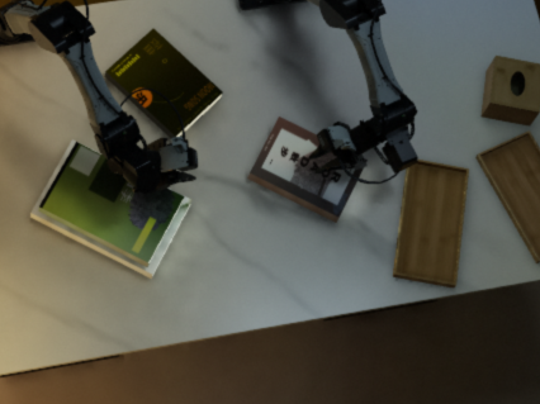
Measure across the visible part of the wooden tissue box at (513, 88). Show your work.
True size: about 14.0 cm
Opposite edges: (507, 121), (519, 59)
Size in the image = sqrt((519 - 507)^2 + (121 - 59)^2) = 63 px
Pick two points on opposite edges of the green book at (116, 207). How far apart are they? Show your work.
True size: about 26.1 cm
Opposite edges: (56, 176), (165, 232)
Size in the image = sqrt((165 - 56)^2 + (232 - 176)^2) = 123 px
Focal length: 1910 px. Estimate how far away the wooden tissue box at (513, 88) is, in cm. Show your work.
Depth = focal length * true size / size in the image = 1910 * 14.0 / 63 = 424.4 cm
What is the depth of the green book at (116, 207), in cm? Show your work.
Depth = focal length * true size / size in the image = 1910 * 26.1 / 123 = 405.3 cm
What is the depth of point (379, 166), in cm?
420.7
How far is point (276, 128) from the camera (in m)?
4.175
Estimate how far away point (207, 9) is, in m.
4.302
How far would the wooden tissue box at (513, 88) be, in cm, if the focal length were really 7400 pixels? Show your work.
Depth = focal length * true size / size in the image = 7400 * 14.0 / 63 = 1644.4 cm
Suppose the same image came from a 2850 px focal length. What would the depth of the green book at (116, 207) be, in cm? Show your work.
Depth = focal length * true size / size in the image = 2850 * 26.1 / 123 = 604.8 cm
